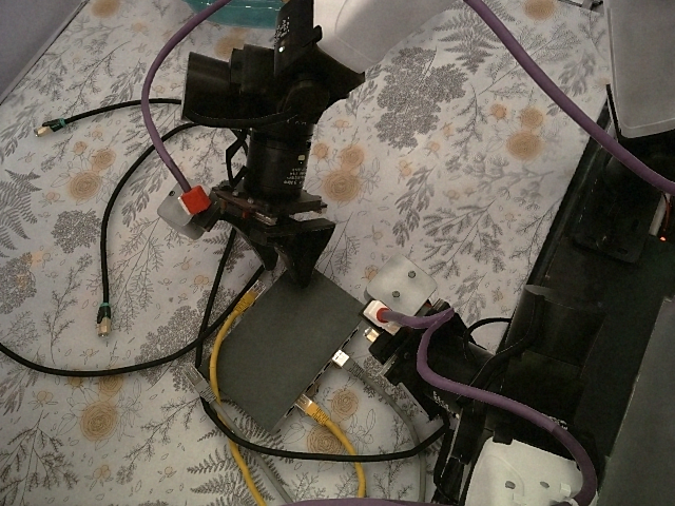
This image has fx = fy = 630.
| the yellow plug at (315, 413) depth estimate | 62.1 centimetres. |
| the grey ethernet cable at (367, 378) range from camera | 63.4 centimetres. |
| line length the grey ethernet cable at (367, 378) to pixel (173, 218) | 25.0 centimetres. |
